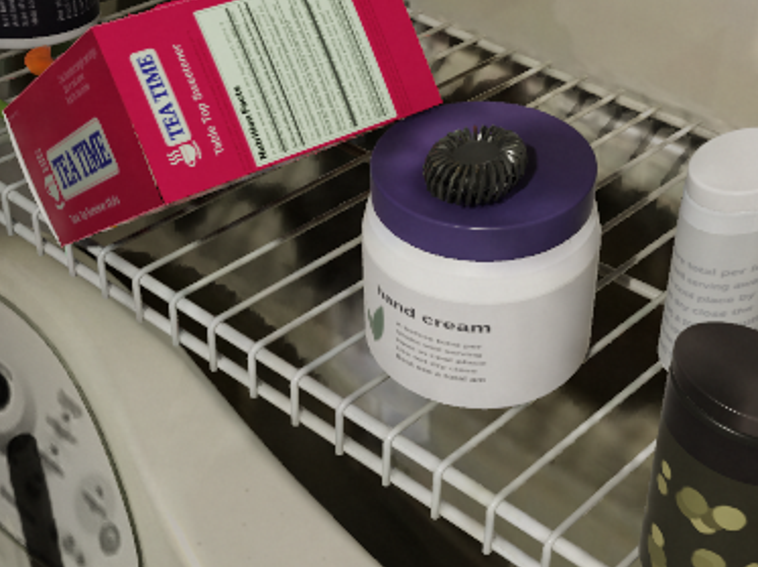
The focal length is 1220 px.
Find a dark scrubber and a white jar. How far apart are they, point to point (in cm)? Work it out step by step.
Dark scrubber: at (464, 151), depth ≈ 42.9 cm
White jar: at (500, 324), depth ≈ 44.0 cm
Gap in the image plane ≈ 6.2 cm
Depth gap = 44.0 − 42.9 = 1.1 cm
Straight-line distance = √(gap in the image plane² + depth gap²) = √(6.2² + 1.1²) = 6.3 cm
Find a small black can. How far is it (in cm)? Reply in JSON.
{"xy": [706, 551], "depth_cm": 37.4}
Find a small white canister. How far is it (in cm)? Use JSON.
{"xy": [712, 285], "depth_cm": 45.1}
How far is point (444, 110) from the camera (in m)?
0.482
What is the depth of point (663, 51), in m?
0.687
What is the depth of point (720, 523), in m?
0.365
